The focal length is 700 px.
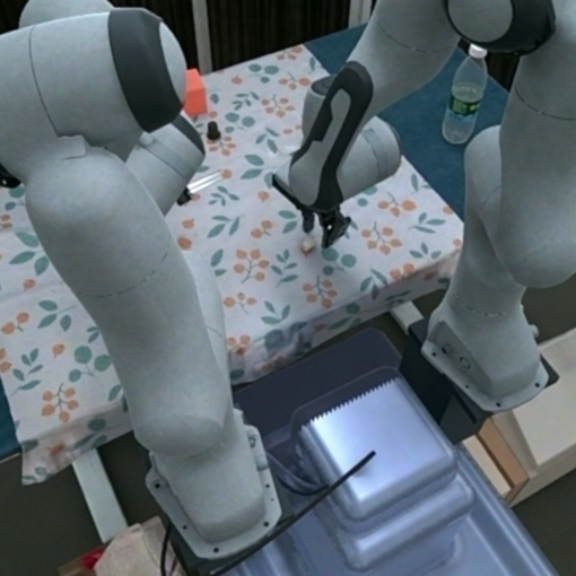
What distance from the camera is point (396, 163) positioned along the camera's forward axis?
1060 mm

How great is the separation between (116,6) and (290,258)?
2.617 ft

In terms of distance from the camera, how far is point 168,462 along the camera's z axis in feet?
3.221

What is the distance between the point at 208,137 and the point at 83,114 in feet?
3.179

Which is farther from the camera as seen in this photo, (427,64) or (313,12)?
(313,12)

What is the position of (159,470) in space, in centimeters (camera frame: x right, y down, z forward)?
(-19.0, 27.1, 104.8)

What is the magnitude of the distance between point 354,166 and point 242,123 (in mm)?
608

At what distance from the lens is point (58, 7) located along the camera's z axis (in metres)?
0.643

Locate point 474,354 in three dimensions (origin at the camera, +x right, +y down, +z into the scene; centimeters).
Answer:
(29.8, 10.5, 111.9)

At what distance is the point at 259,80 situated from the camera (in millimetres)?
1646

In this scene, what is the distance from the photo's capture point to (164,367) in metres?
0.714

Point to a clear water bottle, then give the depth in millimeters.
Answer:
(464, 95), 1413 millimeters

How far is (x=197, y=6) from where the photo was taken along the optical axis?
2.091 metres

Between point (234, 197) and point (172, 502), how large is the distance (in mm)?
635

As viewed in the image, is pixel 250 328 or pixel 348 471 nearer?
pixel 348 471

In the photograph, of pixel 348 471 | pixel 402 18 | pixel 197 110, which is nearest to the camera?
pixel 402 18

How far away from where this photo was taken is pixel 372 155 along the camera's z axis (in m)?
1.029

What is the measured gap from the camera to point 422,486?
42.11 inches
